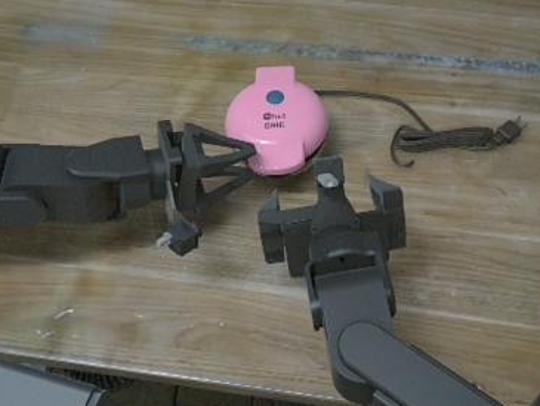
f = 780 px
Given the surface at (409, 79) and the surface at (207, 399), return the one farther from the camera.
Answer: surface at (207, 399)
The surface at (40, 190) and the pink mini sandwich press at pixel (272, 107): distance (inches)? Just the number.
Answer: 11.0
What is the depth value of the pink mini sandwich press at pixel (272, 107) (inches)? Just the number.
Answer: 35.5
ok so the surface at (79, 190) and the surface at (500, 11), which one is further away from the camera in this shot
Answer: surface at (500, 11)
